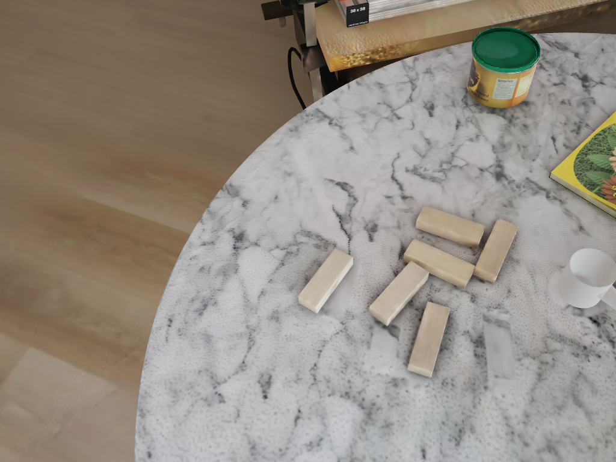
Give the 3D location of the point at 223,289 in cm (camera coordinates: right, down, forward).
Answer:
(-9.7, 6.7, 64.9)

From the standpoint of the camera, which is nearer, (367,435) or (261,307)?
(367,435)

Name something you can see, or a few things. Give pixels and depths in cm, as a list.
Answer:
- wooden block [502,246]: 63.4 cm
- food can [505,49]: 74.3 cm
- tub [497,85]: 74.4 cm

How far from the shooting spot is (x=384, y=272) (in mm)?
645

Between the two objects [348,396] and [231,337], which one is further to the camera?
[231,337]

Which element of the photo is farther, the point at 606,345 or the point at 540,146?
the point at 540,146

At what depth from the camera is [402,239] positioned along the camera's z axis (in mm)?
669

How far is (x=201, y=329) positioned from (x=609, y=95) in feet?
2.048

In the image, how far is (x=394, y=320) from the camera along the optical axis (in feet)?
2.004

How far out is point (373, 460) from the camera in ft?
1.747

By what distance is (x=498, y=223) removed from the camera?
652mm

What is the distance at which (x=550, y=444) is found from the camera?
52.8 cm

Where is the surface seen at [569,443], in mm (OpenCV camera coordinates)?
(244, 197, 528)

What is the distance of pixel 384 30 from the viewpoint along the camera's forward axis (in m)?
0.933

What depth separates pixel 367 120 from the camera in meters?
0.783

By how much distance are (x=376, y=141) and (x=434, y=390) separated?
1.123ft

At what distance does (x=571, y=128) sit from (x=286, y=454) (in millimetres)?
547

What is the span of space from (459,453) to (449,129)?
0.418 metres
